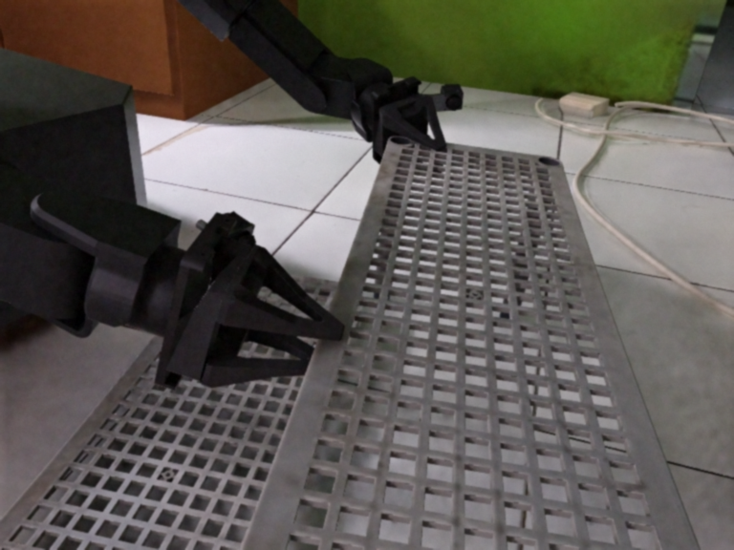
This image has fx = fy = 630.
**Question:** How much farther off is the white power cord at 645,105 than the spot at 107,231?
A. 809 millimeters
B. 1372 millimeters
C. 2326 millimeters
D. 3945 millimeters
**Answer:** B.

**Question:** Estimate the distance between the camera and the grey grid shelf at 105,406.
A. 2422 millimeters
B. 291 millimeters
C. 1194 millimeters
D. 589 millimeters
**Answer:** D.

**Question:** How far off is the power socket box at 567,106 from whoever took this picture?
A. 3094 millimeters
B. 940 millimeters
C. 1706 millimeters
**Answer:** C.

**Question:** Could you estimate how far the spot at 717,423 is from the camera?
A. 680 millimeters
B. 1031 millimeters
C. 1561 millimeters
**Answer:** A.

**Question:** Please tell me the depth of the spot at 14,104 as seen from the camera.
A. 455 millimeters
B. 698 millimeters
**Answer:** B.

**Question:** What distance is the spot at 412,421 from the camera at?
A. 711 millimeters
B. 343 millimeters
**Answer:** B.

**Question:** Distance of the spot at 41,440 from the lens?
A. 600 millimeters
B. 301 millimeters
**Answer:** A.

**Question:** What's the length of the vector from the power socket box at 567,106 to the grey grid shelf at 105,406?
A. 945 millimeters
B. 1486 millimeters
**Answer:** B.

